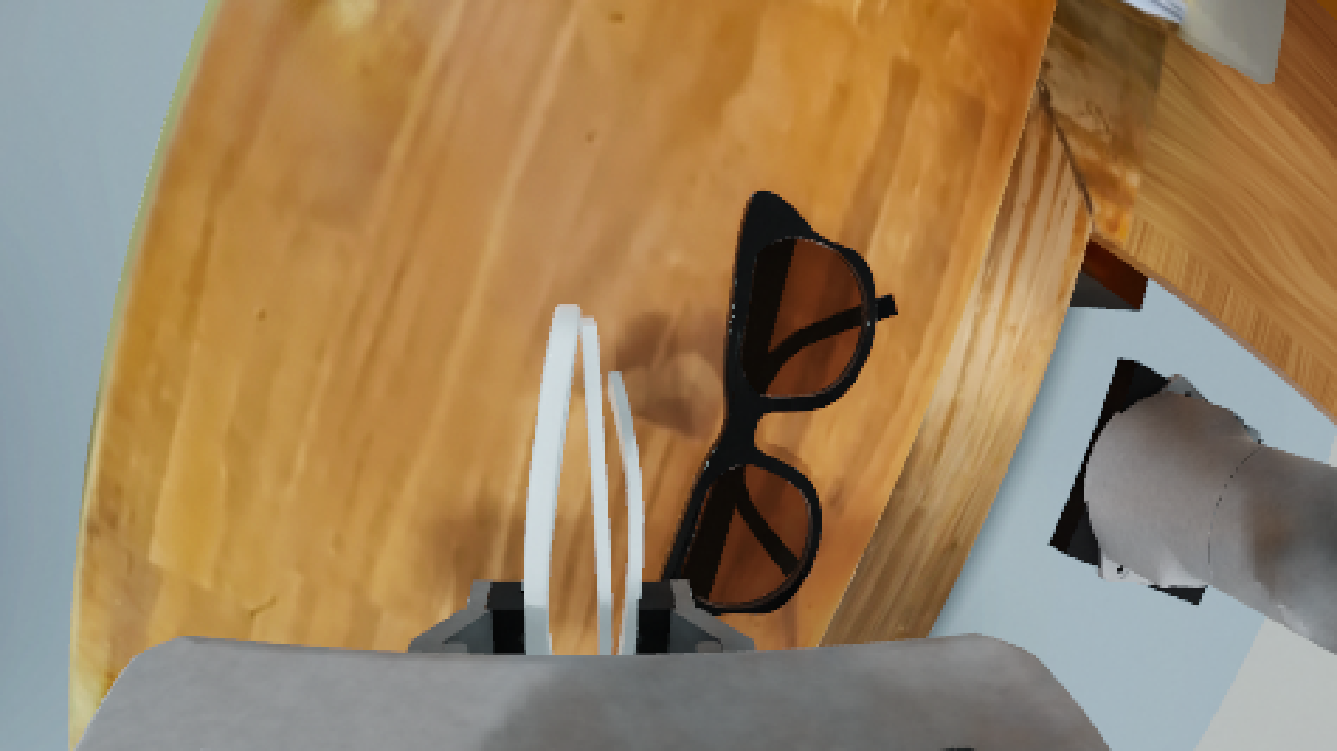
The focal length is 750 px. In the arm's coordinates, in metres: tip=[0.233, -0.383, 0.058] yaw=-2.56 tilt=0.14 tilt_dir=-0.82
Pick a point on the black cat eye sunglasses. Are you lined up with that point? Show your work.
Black cat eye sunglasses: at (736, 552)
Spot straight below the gripper: (583, 503)
Offset right in the image ≈ 0.056 m
Offset up in the image ≈ -0.011 m
Image right, in the arm's axes = (cos(yaw), sin(yaw)) = (cos(-2.56), sin(-2.56)) = (-0.836, -0.549)
Image up, in the arm's axes = (-sin(yaw), cos(yaw)) = (0.549, -0.836)
Move = offset right × image right + offset up × image up = 0.056 × (-0.836, -0.549) + (-0.011) × (0.549, -0.836) = (-0.053, -0.022) m
New position = tip + move = (0.233, -0.383) + (-0.053, -0.022) = (0.180, -0.405) m
Distance to move = √((-0.053)² + (-0.022)²) = 0.057 m
Lined up (within 0.02 m)? 0.057 ≥ 0.02, so no
